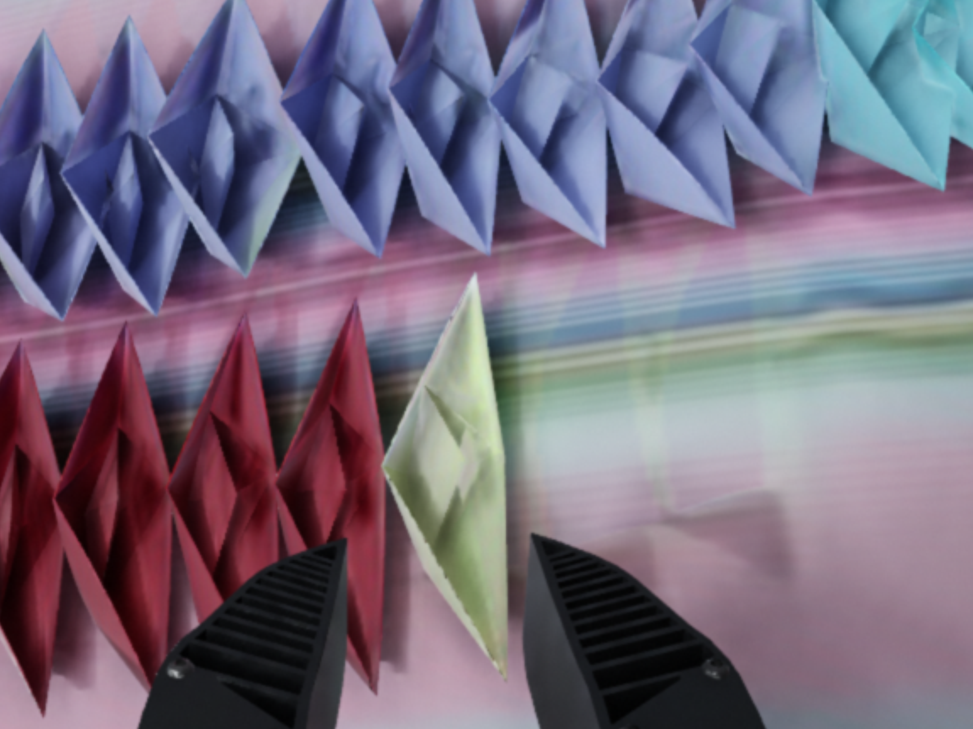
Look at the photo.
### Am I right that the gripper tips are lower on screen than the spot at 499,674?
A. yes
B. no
B. no

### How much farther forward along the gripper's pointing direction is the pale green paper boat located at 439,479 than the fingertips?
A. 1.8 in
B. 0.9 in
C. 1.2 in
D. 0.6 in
A. 1.8 in

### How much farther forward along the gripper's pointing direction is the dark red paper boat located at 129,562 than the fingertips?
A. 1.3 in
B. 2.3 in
B. 2.3 in

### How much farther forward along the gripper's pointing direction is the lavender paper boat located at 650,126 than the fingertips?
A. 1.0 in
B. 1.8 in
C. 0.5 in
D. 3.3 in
D. 3.3 in

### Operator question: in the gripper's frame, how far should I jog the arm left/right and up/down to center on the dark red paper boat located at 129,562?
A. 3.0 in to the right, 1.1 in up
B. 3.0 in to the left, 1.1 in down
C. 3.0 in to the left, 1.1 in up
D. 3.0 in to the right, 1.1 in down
B. 3.0 in to the left, 1.1 in down

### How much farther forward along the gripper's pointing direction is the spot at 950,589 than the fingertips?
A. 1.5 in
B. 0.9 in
B. 0.9 in

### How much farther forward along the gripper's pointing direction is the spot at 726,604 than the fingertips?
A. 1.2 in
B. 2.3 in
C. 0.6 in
A. 1.2 in

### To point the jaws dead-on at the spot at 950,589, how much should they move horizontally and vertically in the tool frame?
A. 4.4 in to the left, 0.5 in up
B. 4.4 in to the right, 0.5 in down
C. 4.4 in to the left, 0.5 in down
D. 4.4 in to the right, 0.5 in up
B. 4.4 in to the right, 0.5 in down

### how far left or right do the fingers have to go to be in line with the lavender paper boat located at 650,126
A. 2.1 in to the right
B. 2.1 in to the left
A. 2.1 in to the right

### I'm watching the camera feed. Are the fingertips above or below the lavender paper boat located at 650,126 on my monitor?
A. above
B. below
B. below

